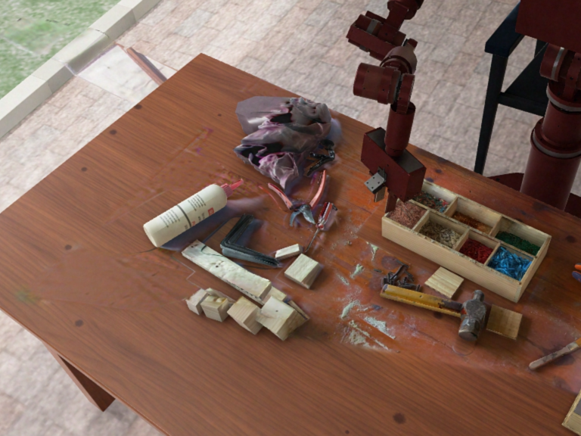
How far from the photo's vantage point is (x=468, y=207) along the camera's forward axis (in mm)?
1414

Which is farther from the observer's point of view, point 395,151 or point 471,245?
point 471,245

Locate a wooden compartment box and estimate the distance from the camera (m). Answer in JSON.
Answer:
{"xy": [495, 281], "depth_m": 1.296}

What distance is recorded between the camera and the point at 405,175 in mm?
1248

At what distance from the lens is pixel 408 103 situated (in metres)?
1.201

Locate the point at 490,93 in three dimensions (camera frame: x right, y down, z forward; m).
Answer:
(0.670, -0.417, 2.211)

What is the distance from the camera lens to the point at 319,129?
1.608 metres

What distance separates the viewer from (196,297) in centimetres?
134.9

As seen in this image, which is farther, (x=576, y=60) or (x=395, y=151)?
(x=576, y=60)

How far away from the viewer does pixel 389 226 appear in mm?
1400

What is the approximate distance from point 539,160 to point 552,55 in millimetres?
308

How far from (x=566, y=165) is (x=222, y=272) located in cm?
91.2

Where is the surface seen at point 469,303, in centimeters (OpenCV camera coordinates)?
(34.5, 16.4, 127.5)

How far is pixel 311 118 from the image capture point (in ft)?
5.332

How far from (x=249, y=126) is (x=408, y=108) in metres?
0.536

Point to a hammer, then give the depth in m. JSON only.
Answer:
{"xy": [474, 316], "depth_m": 1.256}

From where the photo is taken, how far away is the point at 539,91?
2.201 meters

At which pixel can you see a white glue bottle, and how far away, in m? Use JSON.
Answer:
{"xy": [168, 222], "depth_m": 1.455}

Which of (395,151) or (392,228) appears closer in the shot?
(395,151)

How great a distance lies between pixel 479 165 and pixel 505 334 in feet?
4.299
